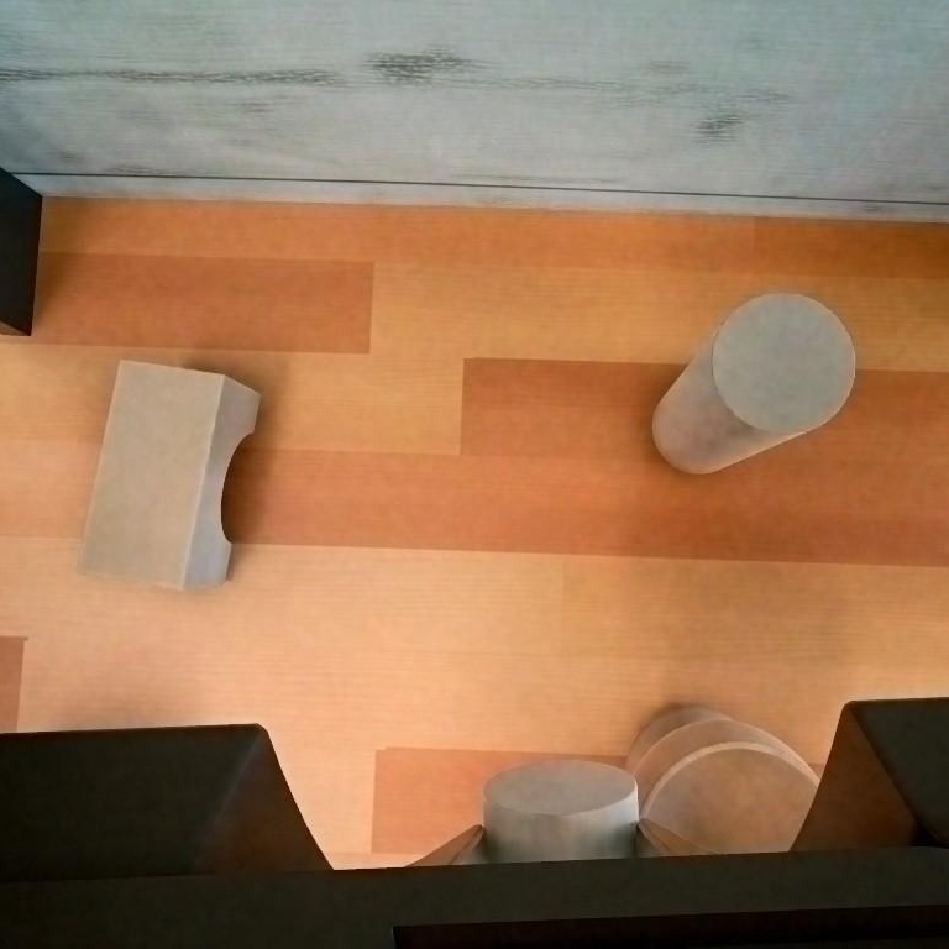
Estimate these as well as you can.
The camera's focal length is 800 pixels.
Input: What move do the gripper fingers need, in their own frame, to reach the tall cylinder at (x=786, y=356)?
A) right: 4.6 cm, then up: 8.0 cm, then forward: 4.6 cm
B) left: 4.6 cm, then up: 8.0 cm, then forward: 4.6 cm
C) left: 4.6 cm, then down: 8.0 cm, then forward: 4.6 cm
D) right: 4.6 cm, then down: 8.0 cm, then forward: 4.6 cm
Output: A
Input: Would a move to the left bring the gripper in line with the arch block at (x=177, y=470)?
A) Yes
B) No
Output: A
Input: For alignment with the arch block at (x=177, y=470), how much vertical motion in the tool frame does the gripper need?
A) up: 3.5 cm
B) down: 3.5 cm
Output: A
